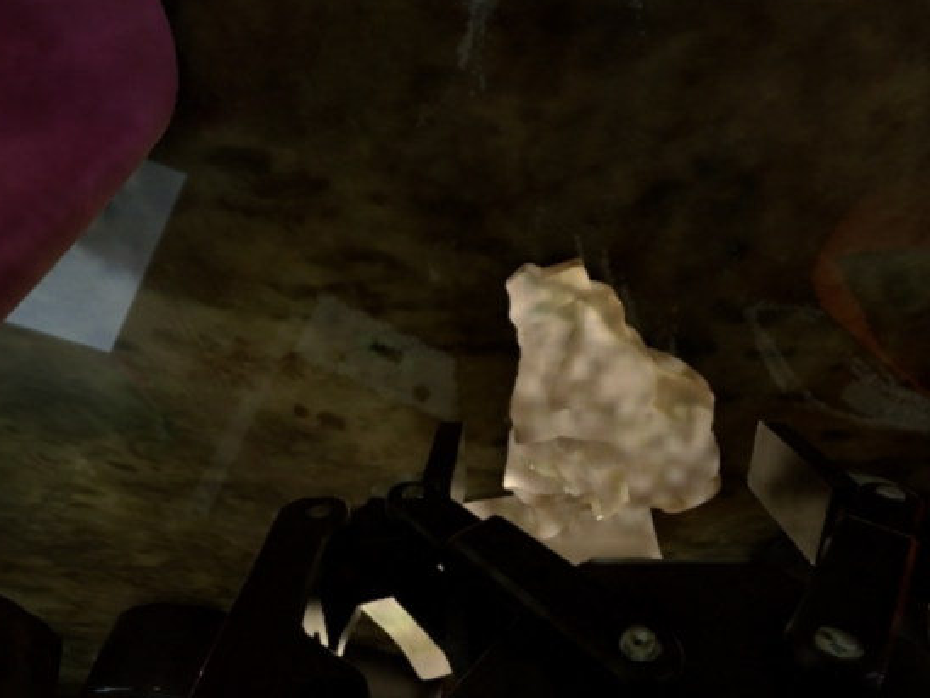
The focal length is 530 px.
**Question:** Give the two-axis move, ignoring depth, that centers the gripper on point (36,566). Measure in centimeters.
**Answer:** 26.1 cm to the left, then 10.2 cm down

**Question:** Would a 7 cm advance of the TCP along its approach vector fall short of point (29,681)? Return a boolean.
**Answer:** false

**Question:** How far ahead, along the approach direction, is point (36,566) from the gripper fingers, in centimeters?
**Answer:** approximately 5.7 cm

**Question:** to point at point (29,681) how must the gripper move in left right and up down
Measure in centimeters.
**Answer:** 28.4 cm to the left, then 17.5 cm down

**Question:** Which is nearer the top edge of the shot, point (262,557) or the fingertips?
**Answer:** the fingertips

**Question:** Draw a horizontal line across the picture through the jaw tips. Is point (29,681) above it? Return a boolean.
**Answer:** false

